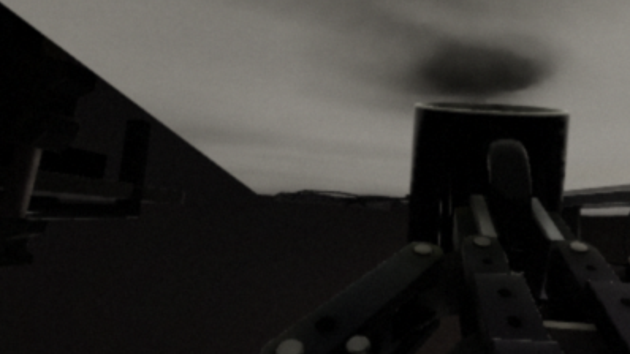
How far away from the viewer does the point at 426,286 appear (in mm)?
106

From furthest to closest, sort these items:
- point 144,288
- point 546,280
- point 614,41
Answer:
point 144,288, point 614,41, point 546,280

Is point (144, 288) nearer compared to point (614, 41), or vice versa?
point (614, 41)

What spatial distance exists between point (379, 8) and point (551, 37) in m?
0.078

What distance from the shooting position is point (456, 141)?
0.167 m

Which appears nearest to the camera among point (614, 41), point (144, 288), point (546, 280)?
point (546, 280)

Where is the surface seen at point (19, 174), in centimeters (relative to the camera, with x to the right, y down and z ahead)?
(-18.2, -0.5, 30.5)

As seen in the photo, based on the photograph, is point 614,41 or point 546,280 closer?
point 546,280

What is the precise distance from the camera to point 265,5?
0.162 metres

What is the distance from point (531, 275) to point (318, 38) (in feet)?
0.453

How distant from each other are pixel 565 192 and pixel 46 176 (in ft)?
2.633

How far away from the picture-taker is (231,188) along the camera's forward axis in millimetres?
1994

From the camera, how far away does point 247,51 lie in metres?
0.213

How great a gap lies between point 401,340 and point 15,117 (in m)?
0.301

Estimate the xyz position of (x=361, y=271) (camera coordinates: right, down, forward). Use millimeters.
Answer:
(271, 455, 1979)

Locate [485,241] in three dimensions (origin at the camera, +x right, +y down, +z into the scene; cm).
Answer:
(5.3, 1.9, 11.1)

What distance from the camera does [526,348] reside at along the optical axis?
0.216 feet

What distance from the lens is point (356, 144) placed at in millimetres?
436

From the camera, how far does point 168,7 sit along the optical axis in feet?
0.581

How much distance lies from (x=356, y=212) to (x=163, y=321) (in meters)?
0.949

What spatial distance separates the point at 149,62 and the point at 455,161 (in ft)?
0.614

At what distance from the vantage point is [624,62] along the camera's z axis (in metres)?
0.160
